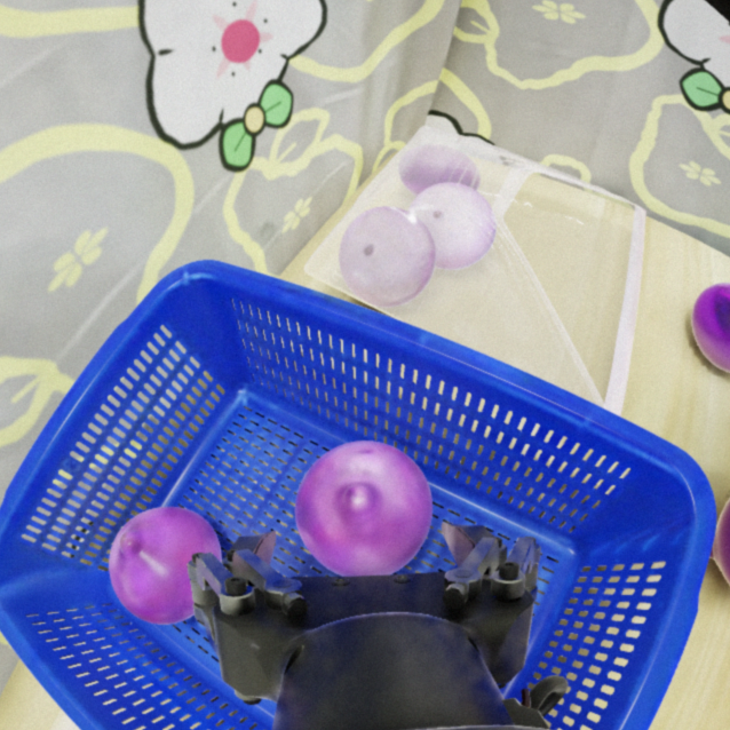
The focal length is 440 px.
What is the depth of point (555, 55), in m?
0.293
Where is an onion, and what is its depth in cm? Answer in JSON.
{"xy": [364, 512], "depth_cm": 21.4}
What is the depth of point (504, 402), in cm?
19.8
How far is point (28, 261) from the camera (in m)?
0.192
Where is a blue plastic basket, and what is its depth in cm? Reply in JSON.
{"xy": [677, 528], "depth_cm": 15.7}
